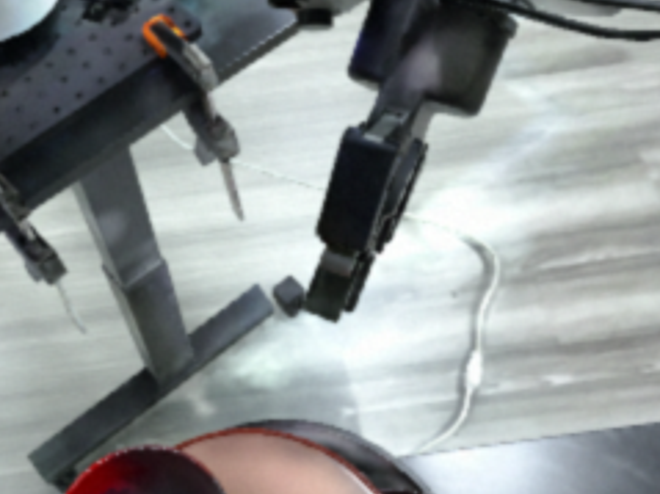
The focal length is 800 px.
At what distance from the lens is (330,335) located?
1518mm

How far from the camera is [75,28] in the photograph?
760 mm

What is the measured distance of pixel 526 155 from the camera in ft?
5.704

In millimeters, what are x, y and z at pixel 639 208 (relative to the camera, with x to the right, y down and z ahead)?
(588, -72, 1689)

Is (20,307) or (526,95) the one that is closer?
(20,307)

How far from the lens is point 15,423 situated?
54.84 inches

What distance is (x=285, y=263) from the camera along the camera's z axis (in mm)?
1587

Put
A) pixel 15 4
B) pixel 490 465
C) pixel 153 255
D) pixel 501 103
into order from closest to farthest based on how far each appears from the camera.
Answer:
pixel 490 465
pixel 15 4
pixel 153 255
pixel 501 103

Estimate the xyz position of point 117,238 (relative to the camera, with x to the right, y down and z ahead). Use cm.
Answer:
(-25.6, -1.0, 94.5)

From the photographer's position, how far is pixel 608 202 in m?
1.692

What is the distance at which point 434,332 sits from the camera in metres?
1.534

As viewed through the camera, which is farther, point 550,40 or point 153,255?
point 550,40

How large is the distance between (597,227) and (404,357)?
0.470 metres

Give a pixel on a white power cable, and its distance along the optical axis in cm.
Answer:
(468, 382), 146.5 cm

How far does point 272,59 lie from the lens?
72.42 inches

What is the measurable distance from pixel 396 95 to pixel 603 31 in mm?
105

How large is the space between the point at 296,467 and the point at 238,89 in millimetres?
1399

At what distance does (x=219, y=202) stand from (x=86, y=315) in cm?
35.9
